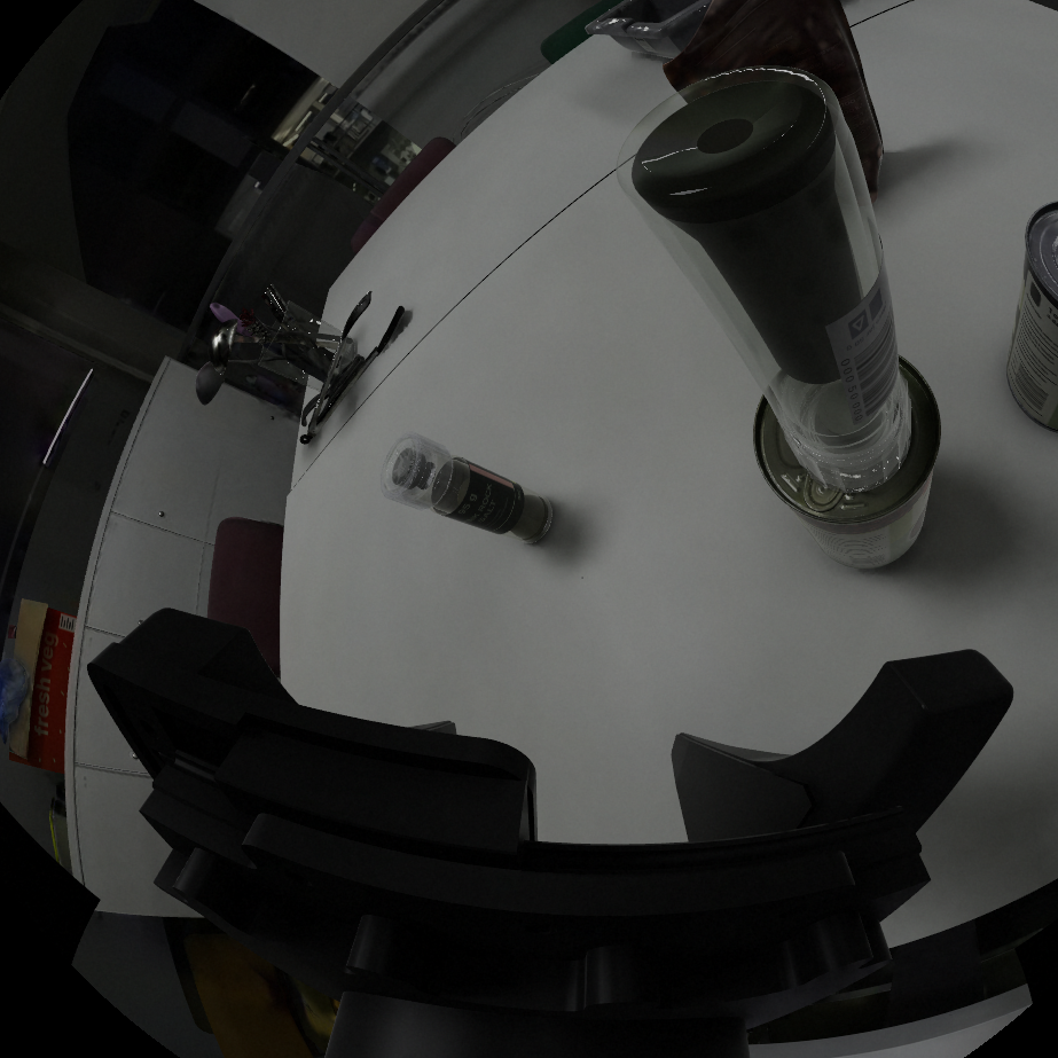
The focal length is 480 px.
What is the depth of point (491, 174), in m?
0.74
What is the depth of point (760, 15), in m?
0.17
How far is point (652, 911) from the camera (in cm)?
2.3
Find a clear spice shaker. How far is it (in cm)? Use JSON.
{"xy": [456, 484], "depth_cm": 30.8}
